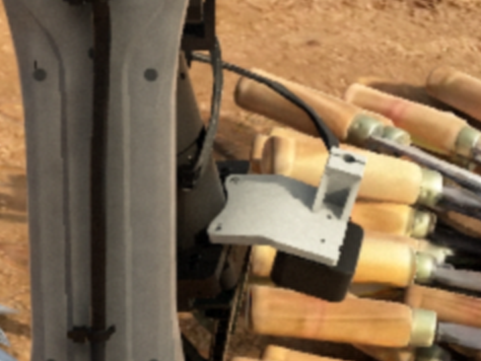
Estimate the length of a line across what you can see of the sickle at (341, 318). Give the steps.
Actual span ≈ 11.3 cm
Opposite edges: (245, 308), (436, 328)
Span in pixels = √((436 - 245)² + (328 - 308)²) = 192 px
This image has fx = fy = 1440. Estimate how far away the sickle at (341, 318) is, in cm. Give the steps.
Depth = focal length · actual span / span in pixels = 1440 · 11.3 / 192 = 84.8 cm
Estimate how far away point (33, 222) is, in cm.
45.7
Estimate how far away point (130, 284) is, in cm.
46.1
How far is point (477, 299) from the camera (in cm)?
88.7
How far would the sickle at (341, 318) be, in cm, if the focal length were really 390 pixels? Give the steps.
Depth = focal length · actual span / span in pixels = 390 · 11.3 / 192 = 23.0 cm
